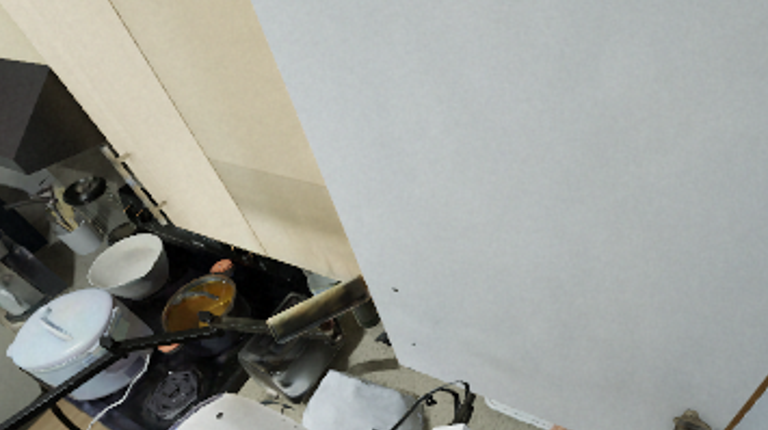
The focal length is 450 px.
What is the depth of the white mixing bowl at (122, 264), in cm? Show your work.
True span ≈ 26.7 cm
Opposite edges: (91, 265), (168, 265)
Span in the image = 168 − 91 = 77 px
Distance from the camera = focal length × true span ÷ span in the image = 450 × 26.7 ÷ 77 = 156.0 cm
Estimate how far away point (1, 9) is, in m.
0.713
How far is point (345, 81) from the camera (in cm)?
34.5
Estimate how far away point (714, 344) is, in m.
0.373
